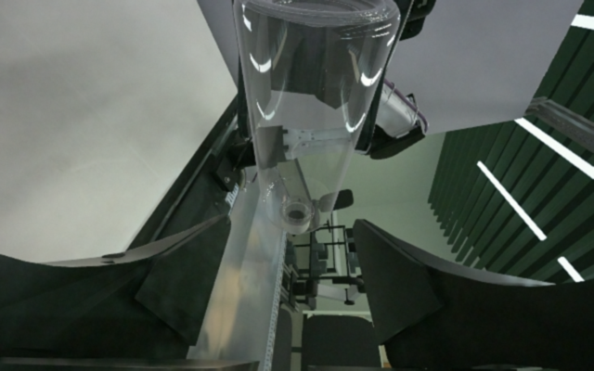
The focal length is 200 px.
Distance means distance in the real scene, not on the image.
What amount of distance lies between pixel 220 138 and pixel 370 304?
0.52 m

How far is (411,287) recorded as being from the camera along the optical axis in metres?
0.08

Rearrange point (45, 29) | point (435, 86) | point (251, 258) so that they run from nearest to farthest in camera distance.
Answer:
1. point (45, 29)
2. point (251, 258)
3. point (435, 86)

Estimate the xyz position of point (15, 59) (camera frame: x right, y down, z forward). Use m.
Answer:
(-0.277, -0.124, 0.200)

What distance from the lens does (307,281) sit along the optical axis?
882 mm

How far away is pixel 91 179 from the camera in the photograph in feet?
0.81

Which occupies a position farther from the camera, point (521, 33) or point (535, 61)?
point (535, 61)

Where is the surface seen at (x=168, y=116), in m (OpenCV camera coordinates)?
(-0.234, -0.126, 0.371)

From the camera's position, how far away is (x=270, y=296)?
0.67 meters

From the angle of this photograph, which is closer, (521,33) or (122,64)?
(122,64)

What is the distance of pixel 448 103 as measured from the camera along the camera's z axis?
0.70m

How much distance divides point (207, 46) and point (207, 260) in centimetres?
59.8

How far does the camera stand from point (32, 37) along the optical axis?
0.21 m

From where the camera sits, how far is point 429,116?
0.73 meters

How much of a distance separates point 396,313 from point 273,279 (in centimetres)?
69.2

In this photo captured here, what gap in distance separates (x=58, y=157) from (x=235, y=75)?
0.58 metres

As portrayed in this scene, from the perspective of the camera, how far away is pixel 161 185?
337 mm

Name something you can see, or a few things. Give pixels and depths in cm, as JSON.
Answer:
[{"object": "clear plastic bottle", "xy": [311, 44], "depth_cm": 5.6}]
